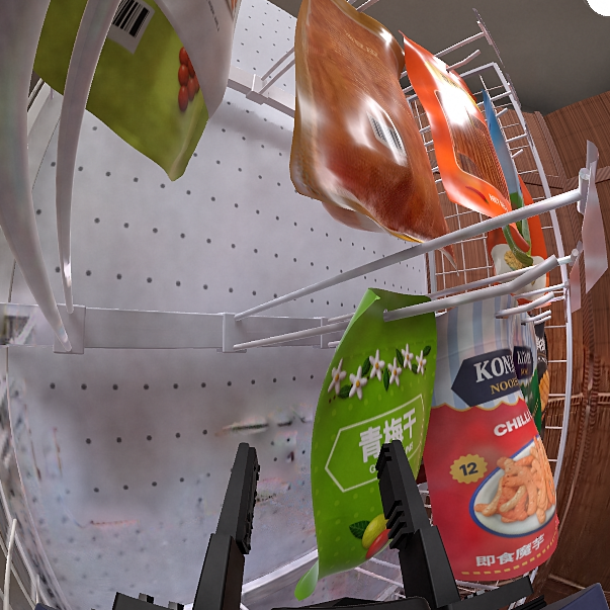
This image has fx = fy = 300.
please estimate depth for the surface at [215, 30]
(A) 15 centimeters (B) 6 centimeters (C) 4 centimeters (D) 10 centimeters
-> B
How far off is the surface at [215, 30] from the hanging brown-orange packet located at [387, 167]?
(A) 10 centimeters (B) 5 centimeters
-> A
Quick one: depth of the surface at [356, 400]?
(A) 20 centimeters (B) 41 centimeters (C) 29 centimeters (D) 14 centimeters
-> D
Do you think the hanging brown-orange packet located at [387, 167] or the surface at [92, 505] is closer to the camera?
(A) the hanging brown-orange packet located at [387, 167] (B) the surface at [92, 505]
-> A
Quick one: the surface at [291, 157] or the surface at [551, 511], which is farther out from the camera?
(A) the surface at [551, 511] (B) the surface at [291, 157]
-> A
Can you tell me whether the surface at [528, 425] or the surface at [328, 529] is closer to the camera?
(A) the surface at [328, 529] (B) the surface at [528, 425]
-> A
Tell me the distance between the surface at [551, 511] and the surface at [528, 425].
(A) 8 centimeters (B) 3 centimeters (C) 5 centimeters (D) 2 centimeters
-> A
